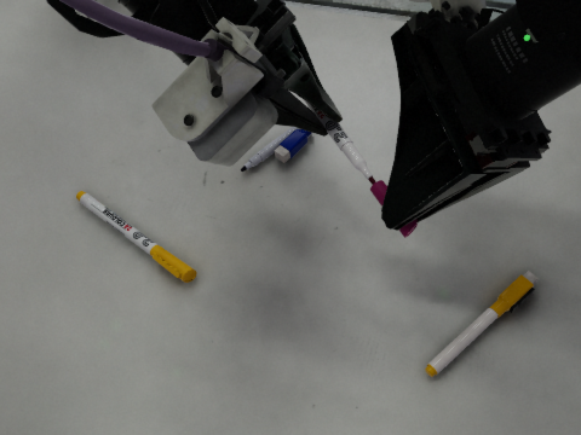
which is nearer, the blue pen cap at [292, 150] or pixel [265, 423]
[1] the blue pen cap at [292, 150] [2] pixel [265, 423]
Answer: [2]
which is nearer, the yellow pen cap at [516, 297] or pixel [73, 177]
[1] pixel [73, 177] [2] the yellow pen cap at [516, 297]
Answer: [2]
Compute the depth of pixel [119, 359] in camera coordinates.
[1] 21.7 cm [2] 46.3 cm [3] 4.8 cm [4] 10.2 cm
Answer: [2]
